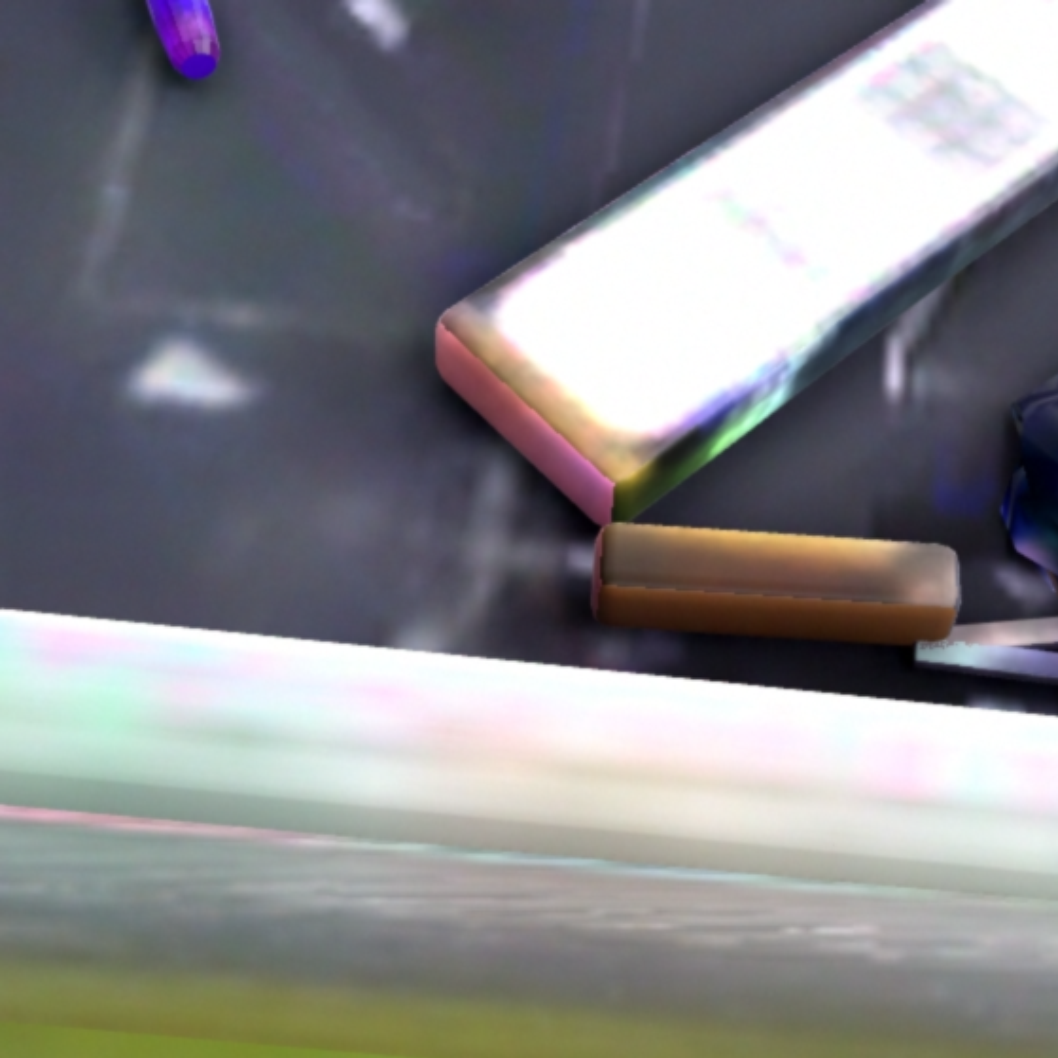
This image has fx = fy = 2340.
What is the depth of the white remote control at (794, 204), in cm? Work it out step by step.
Real span ≈ 5.5 cm
Endpoints: (734, 123), (885, 326)
Span in pixels = √((885 - 734)² + (326 - 123)²) = 253 px
Depth = focal length × real span / span in pixels = 2340 × 5.5 / 253 = 50.9 cm
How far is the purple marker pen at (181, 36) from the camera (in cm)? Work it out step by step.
Real span ≈ 1.2 cm
Endpoints: (162, 43), (213, 26)
Span in pixels = √((213 - 162)² + (43 - 26)²) = 54 px
Depth = focal length × real span / span in pixels = 2340 × 1.2 / 54 = 52.0 cm
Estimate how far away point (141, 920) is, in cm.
24.9
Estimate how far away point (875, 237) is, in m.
0.475
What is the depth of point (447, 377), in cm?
46.0
